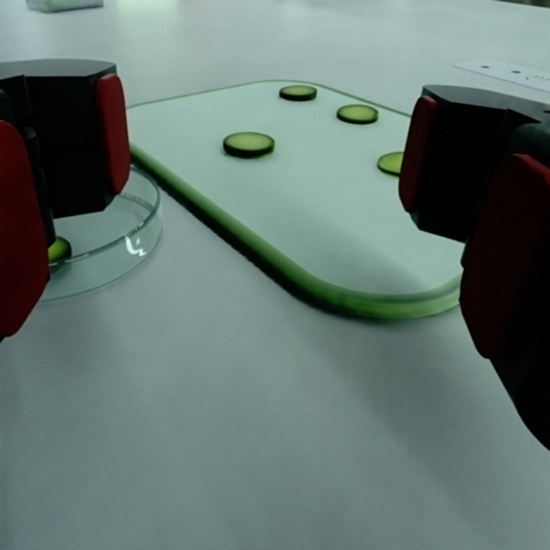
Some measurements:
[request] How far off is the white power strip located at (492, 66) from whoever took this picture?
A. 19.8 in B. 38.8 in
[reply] A.
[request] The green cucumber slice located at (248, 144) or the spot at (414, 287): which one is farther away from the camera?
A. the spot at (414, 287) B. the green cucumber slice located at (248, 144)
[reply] B.
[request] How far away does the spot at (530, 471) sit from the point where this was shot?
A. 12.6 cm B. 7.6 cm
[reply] A.
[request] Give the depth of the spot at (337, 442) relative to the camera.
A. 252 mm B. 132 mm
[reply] B.
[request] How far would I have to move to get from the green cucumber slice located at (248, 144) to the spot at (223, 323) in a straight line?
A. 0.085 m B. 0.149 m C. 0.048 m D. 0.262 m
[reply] B.
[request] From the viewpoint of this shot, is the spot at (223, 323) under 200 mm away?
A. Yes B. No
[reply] A.
